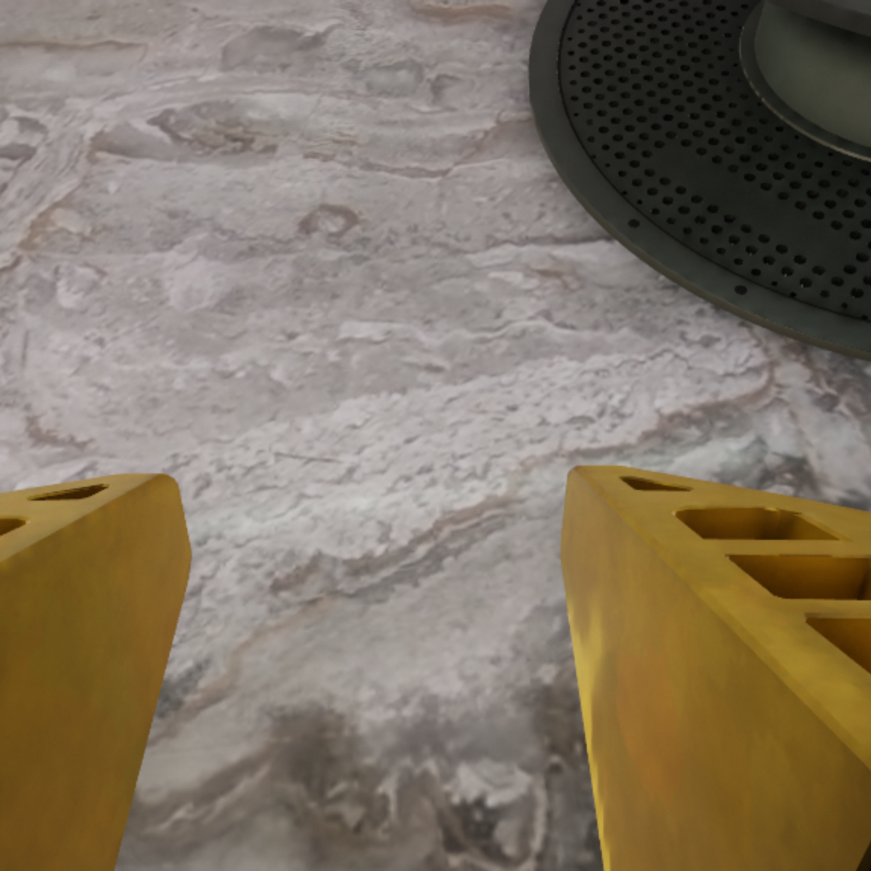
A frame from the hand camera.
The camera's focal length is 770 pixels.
Which way is point <579, 413> from the fingertips, left or right, and how far in inches?
Answer:
Right: 1.4 inches
remaining fingertip advance to point <579, 413> in inches?
Answer:
2.5 inches
